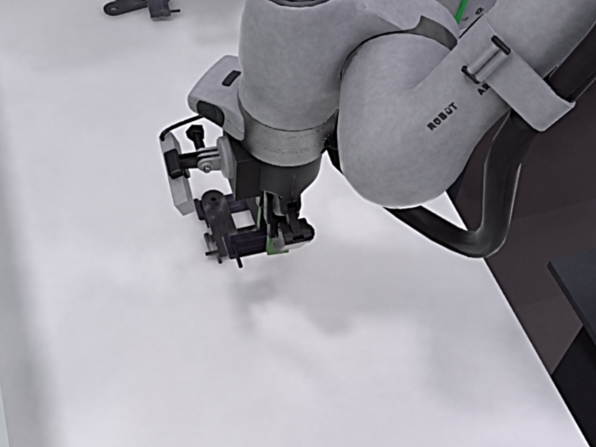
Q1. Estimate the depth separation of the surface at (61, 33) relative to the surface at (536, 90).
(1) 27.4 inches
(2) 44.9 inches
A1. 1

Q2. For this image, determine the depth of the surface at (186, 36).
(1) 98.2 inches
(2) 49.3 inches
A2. 2

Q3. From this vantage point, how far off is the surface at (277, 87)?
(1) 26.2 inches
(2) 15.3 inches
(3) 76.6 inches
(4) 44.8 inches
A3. 1

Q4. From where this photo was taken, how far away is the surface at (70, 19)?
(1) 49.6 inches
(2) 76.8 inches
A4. 1

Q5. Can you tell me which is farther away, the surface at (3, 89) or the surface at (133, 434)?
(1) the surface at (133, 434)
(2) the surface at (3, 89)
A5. 2

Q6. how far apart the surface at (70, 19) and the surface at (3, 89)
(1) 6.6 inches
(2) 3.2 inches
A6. 1

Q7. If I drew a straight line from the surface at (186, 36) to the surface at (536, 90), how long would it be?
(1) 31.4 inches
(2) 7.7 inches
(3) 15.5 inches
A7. 1

